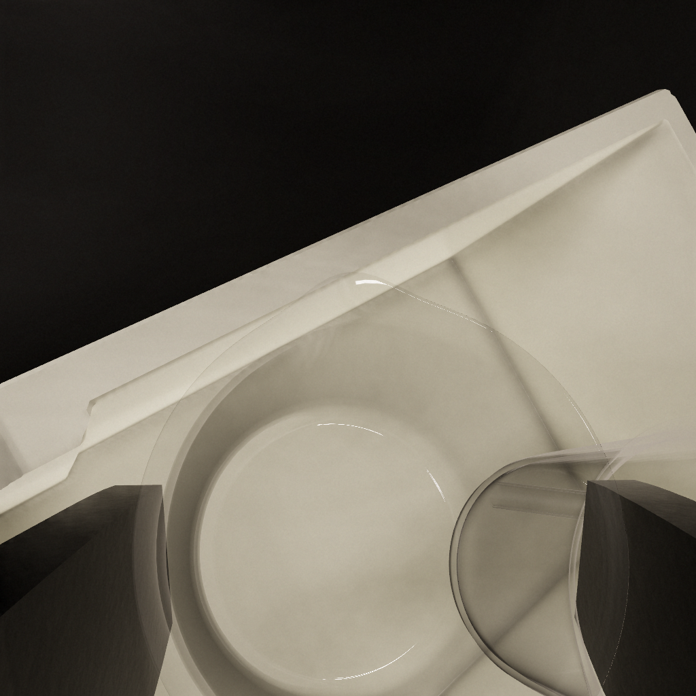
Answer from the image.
Given the point at (x=575, y=149) and the point at (x=58, y=247), return the one farther from the camera.
=> point at (x=58, y=247)
Let me know the depth of the point at (x=315, y=273). Use m. Leave out the unit.
=> 0.125
How far away from the viewer does the point at (x=185, y=347) sit? Use m. Leave out the unit.
=> 0.111
Guess how far the point at (x=648, y=660) is from the lens. Use m. Leave out the unit.
=> 0.067
Quick one: depth of the point at (x=300, y=122)? Use m. Leave out the unit.
=> 0.271
Looking at this photo, what's the depth of the point at (x=30, y=300)? Use m. Leave out the unit.
=> 0.211
